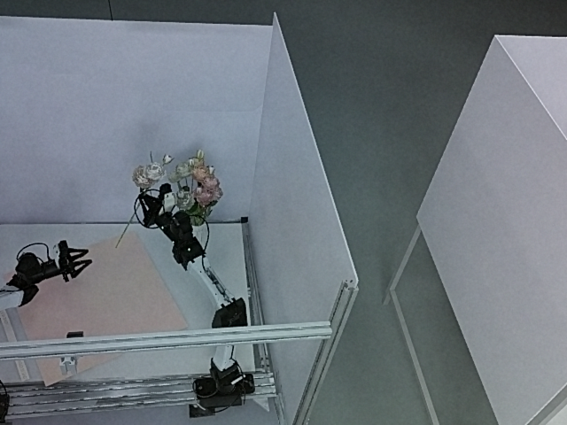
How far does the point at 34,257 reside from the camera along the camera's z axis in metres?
1.931

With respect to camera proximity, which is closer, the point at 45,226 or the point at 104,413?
the point at 104,413

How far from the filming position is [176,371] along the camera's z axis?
2163 mm

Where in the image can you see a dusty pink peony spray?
(209, 181)

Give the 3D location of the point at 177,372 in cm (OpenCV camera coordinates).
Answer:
(-37.3, 56.3, 216.2)

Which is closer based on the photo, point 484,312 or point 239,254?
point 484,312

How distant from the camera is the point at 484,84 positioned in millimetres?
2288

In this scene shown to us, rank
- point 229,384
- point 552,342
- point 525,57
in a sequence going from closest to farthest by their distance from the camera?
point 552,342, point 229,384, point 525,57

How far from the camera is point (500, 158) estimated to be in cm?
219.0

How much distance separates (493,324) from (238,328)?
1254 millimetres

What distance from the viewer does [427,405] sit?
2874 millimetres

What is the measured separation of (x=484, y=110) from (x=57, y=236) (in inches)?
68.77

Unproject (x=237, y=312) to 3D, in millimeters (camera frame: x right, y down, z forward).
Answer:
(-134, 294, 1809)

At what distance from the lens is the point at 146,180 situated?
1.840 meters

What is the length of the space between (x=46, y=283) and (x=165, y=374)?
0.599 m

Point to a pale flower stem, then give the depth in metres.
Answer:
(141, 173), 1.869 metres

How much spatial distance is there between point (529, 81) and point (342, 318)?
149.4 cm

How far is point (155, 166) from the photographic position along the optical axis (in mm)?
1814

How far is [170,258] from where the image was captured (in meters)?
2.494
